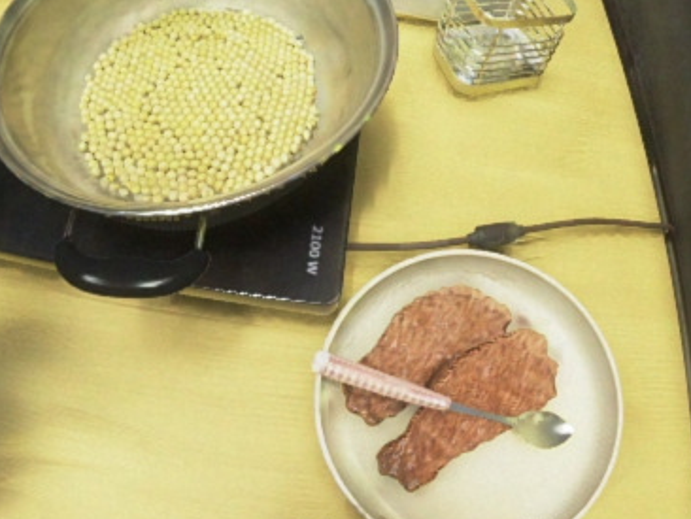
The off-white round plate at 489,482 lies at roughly 341 millimetres from the camera.
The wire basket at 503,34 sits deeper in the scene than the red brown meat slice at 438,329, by 138 millimetres.
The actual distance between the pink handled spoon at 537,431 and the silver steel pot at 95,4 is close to 467 millimetres.
